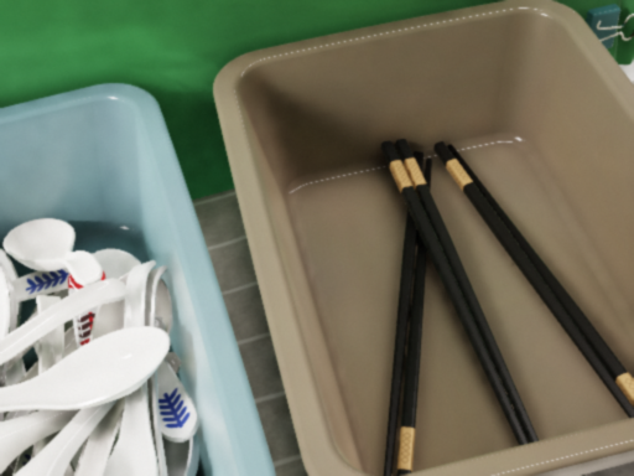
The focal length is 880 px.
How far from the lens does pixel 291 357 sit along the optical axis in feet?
1.265

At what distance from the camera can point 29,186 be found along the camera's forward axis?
0.529 metres

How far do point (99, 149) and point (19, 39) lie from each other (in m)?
0.078

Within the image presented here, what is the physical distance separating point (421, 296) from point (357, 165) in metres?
0.117

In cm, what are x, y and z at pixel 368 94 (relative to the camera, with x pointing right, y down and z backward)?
(3.2, -9.0, -55.2)

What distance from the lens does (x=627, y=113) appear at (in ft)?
1.557

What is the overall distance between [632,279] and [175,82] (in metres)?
0.289

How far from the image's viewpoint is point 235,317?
514 mm

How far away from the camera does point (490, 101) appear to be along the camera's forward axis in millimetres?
572

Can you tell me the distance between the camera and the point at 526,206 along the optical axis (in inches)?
21.59

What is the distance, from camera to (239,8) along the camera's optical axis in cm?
51.3

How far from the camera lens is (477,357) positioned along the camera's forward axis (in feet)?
1.572

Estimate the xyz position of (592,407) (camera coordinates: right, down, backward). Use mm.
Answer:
(142, 87, -454)

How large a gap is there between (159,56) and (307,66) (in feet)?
0.291

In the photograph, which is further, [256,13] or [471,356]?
[256,13]

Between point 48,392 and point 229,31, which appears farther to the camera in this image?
point 229,31
